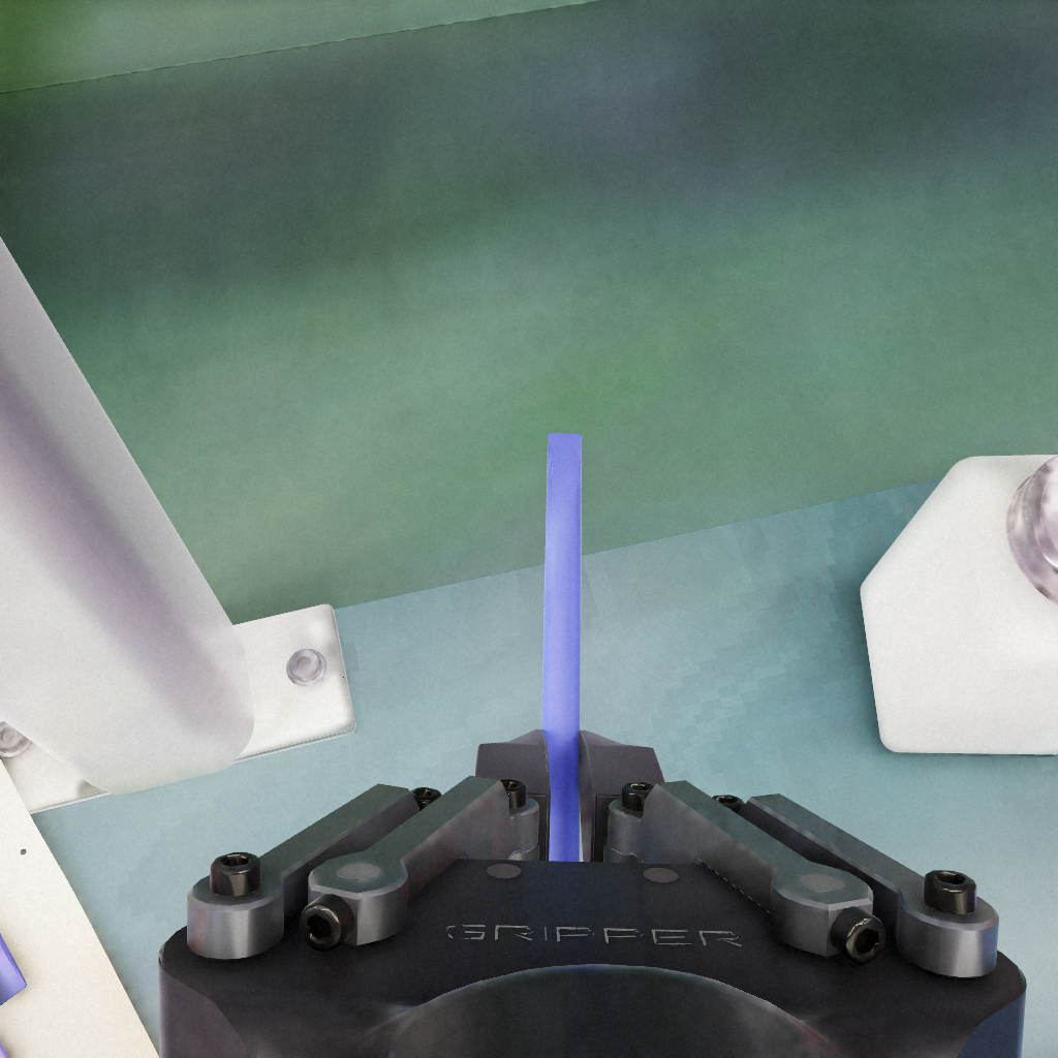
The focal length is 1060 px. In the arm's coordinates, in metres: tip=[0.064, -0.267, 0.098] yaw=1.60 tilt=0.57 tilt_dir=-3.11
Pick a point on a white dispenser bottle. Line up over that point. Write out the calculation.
White dispenser bottle: at (941, 622)
Where the gripper would land: (549, 815)
Error right in the picture ~ 0.096 m
Error up in the picture ~ 0.038 m
Picture right, in the arm's axes = (cos(yaw), sin(yaw)) = (cos(1.60), sin(1.60)) = (-0.029, 1.000)
Picture up, in the arm's axes = (-sin(yaw), cos(yaw)) = (-1.000, -0.029)
Move = error right * picture right + error up * picture up = 0.096 * (-0.029, 1.000) + 0.038 * (-1.000, -0.029) = (-0.041, 0.095) m
Goal = tip + move = (0.064, -0.267) + (-0.041, 0.095) = (0.023, -0.172) m
Length of the move = sqrt((-0.041)**2 + 0.095**2) = 0.103 m
Lined up before the move (within 0.02 m)? 0.103 >= 0.02, so no
